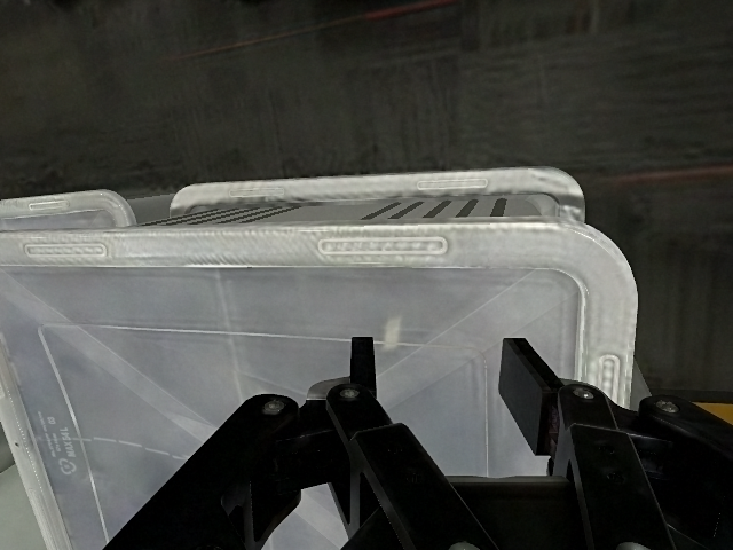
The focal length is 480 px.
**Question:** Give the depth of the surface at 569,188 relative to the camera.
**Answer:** 559 mm

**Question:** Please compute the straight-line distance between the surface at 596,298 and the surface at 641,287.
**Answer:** 676 mm

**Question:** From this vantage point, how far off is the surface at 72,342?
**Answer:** 443 mm

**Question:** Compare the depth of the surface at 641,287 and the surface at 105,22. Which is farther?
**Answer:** the surface at 105,22

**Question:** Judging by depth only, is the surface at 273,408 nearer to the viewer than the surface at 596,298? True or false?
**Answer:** true

